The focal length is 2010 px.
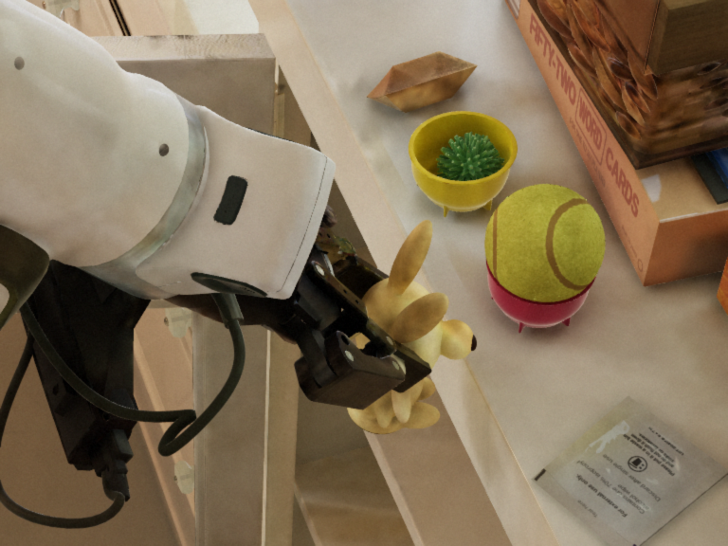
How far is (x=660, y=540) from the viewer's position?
3.318 ft

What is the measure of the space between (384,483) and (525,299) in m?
0.799

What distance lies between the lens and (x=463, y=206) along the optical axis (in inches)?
44.48

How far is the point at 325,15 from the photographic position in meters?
1.251

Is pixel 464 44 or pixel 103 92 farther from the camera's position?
pixel 464 44

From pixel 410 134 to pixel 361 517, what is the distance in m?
0.694

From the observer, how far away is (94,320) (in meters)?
0.903

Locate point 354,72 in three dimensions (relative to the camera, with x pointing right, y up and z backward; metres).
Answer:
(-0.006, 0.121, -1.219)

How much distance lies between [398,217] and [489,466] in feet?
0.513

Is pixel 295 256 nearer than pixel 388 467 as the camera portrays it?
Yes

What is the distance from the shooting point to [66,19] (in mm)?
2295

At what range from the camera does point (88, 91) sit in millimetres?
793

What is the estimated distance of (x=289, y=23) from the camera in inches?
49.58

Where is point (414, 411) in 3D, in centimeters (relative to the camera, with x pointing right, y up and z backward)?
(2.7, -7.4, -106.9)

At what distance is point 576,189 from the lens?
1.166 m

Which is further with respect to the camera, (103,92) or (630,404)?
(630,404)

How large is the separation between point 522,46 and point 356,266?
0.916 feet

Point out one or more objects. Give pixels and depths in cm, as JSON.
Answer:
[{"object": "pink cup", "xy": [546, 318], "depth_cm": 107.2}, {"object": "dark book", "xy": [703, 171], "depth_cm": 109.9}, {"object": "wipe sachet", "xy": [619, 455], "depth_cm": 103.9}, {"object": "yellow bunny figurine", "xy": [397, 293], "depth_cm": 101.5}, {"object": "yellow green ball", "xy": [557, 255], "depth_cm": 103.8}]
